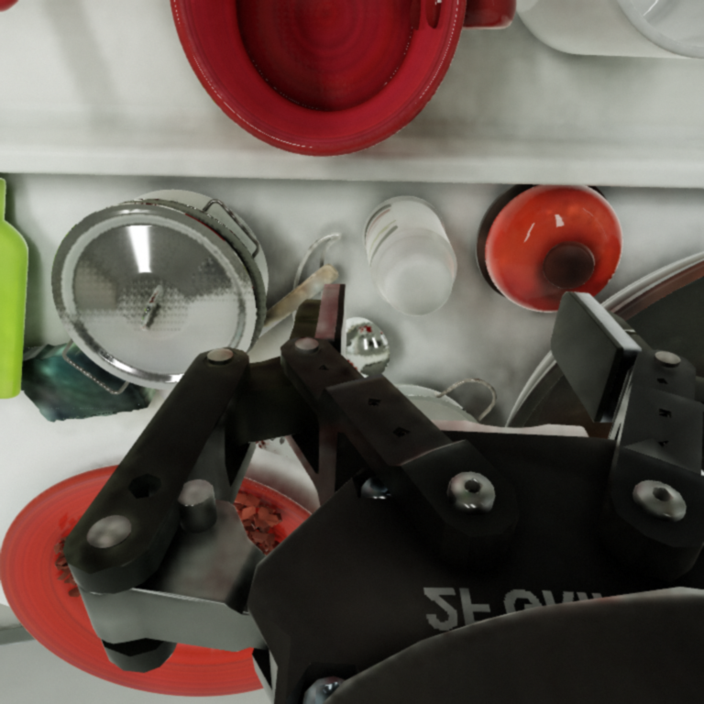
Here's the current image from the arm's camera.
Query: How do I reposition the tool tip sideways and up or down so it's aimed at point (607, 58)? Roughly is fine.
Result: 8 cm right, 7 cm up
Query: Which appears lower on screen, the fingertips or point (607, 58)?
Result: the fingertips
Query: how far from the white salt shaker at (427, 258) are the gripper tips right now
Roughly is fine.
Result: 5 cm
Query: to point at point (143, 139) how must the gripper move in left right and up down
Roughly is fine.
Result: 13 cm left, 4 cm up
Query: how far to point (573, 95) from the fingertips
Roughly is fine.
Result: 15 cm
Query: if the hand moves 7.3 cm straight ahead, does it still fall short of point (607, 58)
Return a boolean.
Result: true
